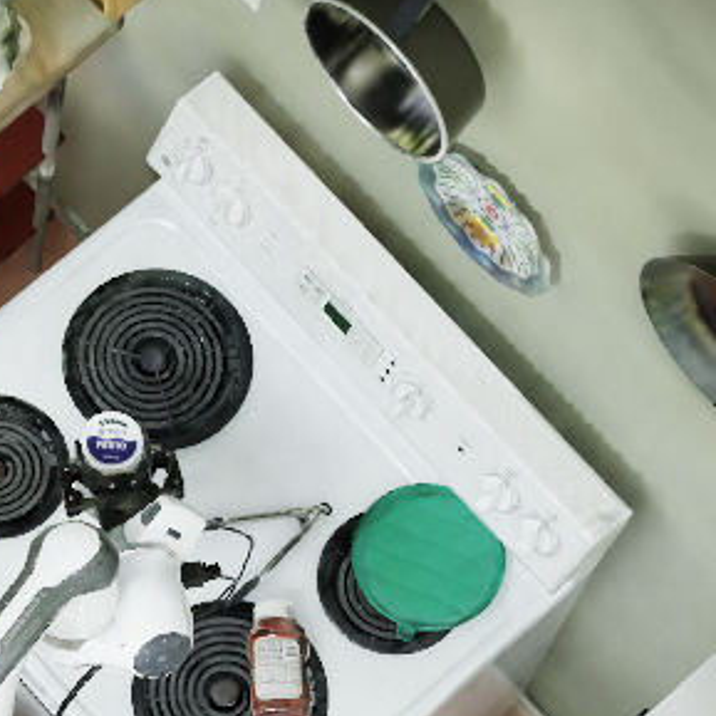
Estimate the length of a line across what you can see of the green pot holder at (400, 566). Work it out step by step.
Real span ~ 19.3 cm
Edge pixels: (373, 503), (473, 616)
Apparent span = sqrt((473 - 373)**2 + (616 - 503)**2) = 151 px
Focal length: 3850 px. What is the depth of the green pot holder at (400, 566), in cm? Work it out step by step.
Depth = focal length * real span / apparent span = 3850 * 19.3 / 151 = 492.1 cm
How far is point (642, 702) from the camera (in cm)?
529.2
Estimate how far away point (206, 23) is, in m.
4.879
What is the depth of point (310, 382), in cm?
494.6
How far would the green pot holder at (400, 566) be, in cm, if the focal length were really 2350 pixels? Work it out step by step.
Depth = focal length * real span / apparent span = 2350 * 19.3 / 151 = 300.4 cm
